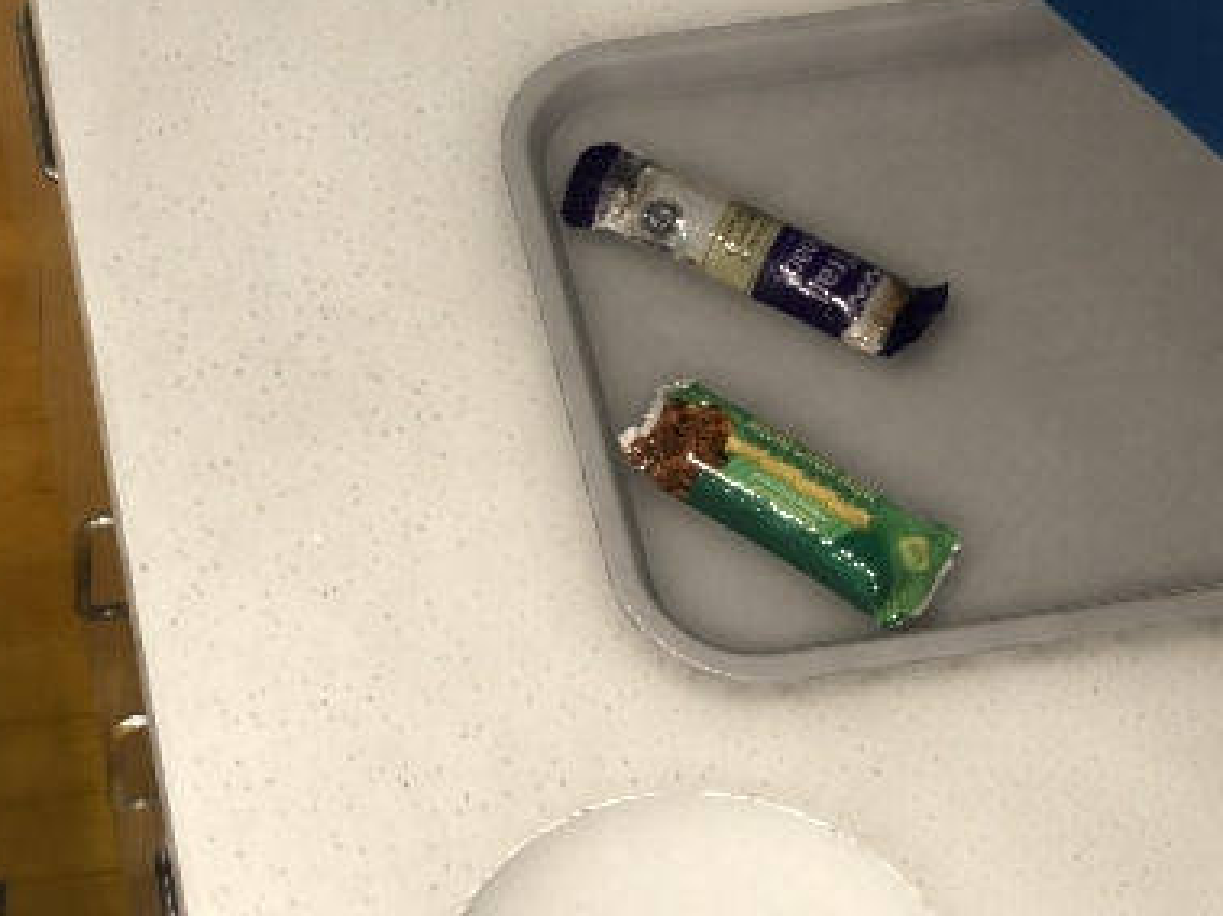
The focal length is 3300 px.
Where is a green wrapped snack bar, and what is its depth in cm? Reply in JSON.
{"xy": [820, 503], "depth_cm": 129.3}
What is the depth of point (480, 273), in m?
1.372
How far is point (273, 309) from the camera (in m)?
1.361
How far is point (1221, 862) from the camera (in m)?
1.264
